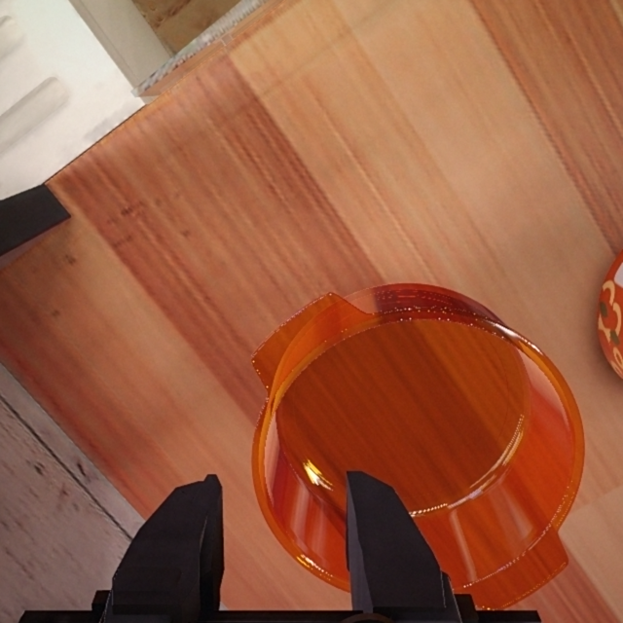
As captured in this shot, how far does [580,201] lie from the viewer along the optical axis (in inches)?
7.98

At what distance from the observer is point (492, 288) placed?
211mm

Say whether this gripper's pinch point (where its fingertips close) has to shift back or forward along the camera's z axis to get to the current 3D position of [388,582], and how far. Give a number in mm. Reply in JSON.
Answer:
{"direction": "back", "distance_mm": 44}

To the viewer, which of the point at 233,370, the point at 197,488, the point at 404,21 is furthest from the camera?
the point at 233,370

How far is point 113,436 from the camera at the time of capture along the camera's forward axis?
0.225 m

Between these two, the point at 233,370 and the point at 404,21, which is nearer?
the point at 404,21

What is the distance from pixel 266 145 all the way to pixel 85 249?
61 millimetres

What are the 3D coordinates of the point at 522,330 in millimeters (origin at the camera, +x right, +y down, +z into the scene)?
(63, 6, 215)

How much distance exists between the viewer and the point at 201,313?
21.3 cm

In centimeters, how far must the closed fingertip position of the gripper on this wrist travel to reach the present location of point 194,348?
6.5

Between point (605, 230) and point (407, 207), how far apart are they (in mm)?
58

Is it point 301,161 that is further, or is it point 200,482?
point 301,161

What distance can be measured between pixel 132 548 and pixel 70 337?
9.3cm

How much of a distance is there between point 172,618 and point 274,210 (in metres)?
0.115

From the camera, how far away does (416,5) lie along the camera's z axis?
0.187m

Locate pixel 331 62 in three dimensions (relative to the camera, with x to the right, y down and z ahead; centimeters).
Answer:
(0.5, -6.7, 19.2)

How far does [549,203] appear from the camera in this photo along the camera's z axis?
0.203 meters

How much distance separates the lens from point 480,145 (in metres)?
0.198

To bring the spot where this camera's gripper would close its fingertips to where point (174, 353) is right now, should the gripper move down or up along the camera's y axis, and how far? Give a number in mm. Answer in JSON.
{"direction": "up", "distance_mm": 37}

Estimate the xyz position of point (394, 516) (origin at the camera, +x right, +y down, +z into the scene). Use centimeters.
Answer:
(1.8, 4.3, 15.1)

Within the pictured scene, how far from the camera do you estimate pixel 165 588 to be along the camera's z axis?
12.9cm

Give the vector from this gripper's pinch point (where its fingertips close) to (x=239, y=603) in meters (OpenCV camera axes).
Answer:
(-0.019, 0.049, 0.071)

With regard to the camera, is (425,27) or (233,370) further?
(233,370)

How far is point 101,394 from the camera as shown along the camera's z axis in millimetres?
221

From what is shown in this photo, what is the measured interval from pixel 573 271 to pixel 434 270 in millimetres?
41

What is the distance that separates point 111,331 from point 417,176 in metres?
0.101

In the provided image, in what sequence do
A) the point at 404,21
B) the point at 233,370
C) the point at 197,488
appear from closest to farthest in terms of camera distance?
the point at 197,488 → the point at 404,21 → the point at 233,370
